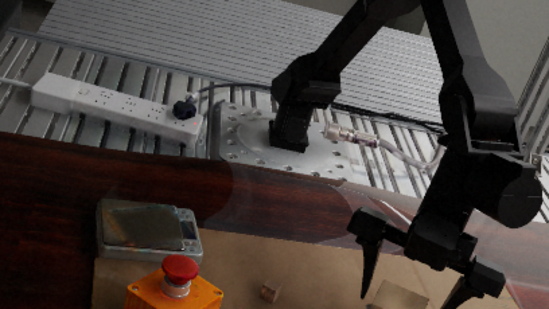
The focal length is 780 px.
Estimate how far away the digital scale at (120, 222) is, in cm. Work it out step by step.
Physical size: about 12.7 cm
Edges: (96, 227), (198, 235)
Apparent size = sqrt((198 - 96)^2 + (235 - 227)^2) = 102 px
Distance from the camera = focal length * physical size / apparent size = 780 * 12.7 / 102 = 97.1 cm
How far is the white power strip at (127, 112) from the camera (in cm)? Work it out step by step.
Physical size: about 26.5 cm
Edges: (32, 86), (199, 133)
Apparent size = sqrt((199 - 32)^2 + (133 - 86)^2) = 173 px
Distance from the camera = focal length * physical size / apparent size = 780 * 26.5 / 173 = 119.5 cm
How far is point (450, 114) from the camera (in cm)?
84.7
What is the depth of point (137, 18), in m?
1.950
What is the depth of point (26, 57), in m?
1.353
